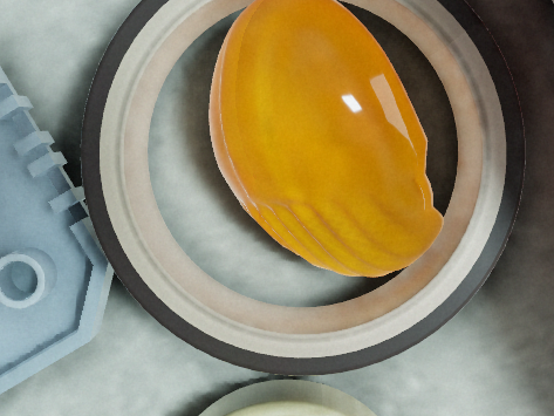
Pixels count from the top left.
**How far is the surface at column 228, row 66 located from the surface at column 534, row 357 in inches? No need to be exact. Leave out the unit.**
2

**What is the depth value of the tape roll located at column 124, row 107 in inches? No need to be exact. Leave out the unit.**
4

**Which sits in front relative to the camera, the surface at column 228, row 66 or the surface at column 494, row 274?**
surface at column 228, row 66

